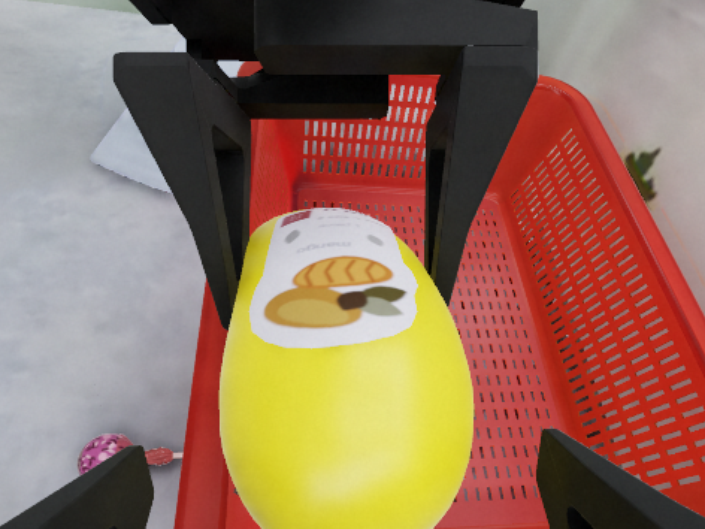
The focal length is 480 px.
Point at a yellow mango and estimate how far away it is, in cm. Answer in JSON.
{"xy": [384, 466], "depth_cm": 8.8}
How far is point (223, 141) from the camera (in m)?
0.155
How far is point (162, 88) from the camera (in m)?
0.119
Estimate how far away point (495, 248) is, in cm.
40.8
